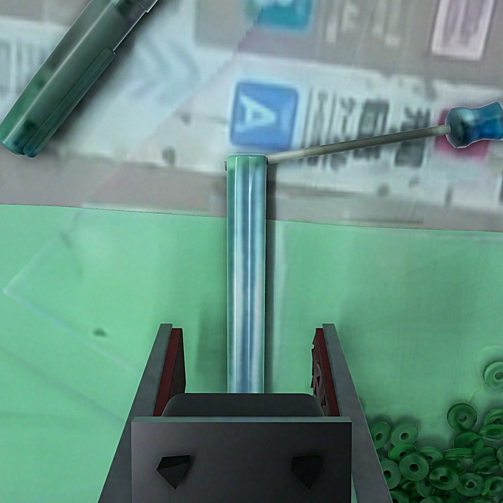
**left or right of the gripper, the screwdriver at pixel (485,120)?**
right

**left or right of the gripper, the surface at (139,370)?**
left

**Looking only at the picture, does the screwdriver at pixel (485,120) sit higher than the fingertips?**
yes

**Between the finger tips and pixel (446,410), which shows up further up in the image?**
the finger tips

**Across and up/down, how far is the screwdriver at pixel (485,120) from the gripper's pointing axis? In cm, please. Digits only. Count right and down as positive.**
7.0, -6.5

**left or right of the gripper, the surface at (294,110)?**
right

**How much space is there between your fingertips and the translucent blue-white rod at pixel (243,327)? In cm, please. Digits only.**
1.3

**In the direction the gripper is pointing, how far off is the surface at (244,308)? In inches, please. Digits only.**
0.6

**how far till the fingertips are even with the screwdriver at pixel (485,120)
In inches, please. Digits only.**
1.1

